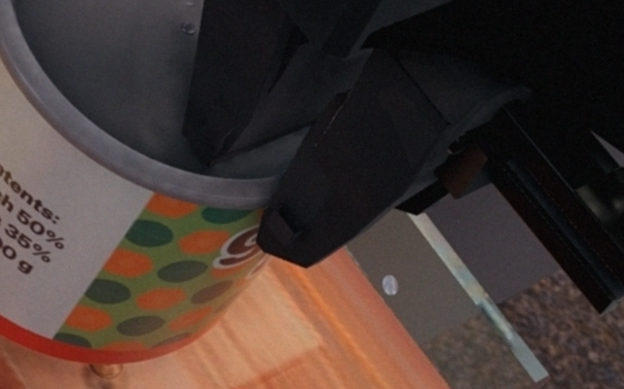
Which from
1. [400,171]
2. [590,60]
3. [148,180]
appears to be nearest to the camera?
[590,60]

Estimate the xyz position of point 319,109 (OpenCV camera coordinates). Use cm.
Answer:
(0.1, -1.2, 28.9)

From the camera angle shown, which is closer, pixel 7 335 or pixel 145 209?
pixel 145 209

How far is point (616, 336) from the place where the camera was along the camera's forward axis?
1147mm

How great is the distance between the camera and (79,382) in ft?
1.165

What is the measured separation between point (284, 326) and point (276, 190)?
110mm

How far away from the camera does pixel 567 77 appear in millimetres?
226

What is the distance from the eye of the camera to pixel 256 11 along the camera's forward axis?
259 millimetres

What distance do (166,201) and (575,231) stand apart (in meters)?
0.061

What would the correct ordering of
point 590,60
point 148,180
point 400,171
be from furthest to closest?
point 148,180 → point 400,171 → point 590,60

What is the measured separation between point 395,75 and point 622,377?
90.9 centimetres

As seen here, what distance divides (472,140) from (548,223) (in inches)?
0.56

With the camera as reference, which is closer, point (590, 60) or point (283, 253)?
point (590, 60)

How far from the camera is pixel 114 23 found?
0.960 ft

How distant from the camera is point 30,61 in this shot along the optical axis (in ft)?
0.899

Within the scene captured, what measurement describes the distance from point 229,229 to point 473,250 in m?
0.611

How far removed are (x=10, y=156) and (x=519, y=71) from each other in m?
0.089

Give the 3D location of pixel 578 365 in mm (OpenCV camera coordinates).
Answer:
(151, 97, 1124)

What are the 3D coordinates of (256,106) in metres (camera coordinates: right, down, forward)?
(-0.008, -0.012, 0.271)

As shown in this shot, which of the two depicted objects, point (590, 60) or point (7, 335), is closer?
point (590, 60)

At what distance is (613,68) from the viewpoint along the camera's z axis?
230mm

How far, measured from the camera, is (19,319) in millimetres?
308

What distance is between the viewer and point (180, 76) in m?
0.293
